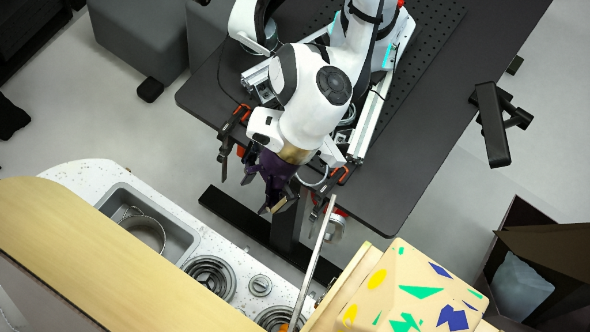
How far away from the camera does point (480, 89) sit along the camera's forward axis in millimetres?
1561

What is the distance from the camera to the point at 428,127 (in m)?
1.938

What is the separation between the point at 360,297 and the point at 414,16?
0.983 metres

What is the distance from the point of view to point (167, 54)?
8.535ft

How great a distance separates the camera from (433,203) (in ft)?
8.655

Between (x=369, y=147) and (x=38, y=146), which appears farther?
(x=38, y=146)

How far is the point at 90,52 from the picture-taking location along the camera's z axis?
2.811 meters

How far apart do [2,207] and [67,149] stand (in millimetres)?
1187

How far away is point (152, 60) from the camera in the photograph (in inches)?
103.56

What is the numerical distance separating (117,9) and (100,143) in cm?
42.3

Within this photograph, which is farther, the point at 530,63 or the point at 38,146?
the point at 530,63

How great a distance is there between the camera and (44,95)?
8.930 ft

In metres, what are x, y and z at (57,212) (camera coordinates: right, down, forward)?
(-0.418, 0.082, 1.478)

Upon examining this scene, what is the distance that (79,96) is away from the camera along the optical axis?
2730 mm

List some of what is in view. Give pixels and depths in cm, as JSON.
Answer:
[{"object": "silver aluminium extrusion", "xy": [373, 103], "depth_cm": 191.1}]

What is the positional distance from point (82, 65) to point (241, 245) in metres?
0.829

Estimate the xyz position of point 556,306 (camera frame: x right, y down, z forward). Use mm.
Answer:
(692, 373, 2217)
